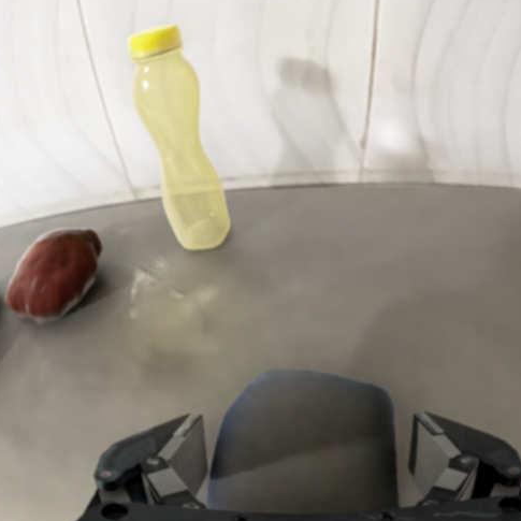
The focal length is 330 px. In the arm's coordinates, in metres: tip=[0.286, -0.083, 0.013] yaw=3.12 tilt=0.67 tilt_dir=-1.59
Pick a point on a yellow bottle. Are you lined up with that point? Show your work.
Yellow bottle: pixel (161, 75)
Spot straight below the gripper: (307, 451)
Error right in the image ≈ -0.083 m
Error up in the image ≈ 0.152 m
Image right, in the arm's axes = (cos(yaw), sin(yaw)) = (cos(3.12), sin(3.12)) = (-1.000, 0.022)
Image up, in the arm's axes = (-sin(yaw), cos(yaw)) = (-0.022, -1.000)
Move = error right × image right + error up × image up = -0.083 × (-1.000, 0.022) + 0.152 × (-0.022, -1.000) = (0.080, -0.154) m
New position = tip + move = (0.286, -0.083) + (0.080, -0.154) = (0.366, -0.237) m
Distance to move = √(0.080² + (-0.154)²) = 0.174 m
Lined up (within 0.02 m)? 0.174 ≥ 0.02, so no
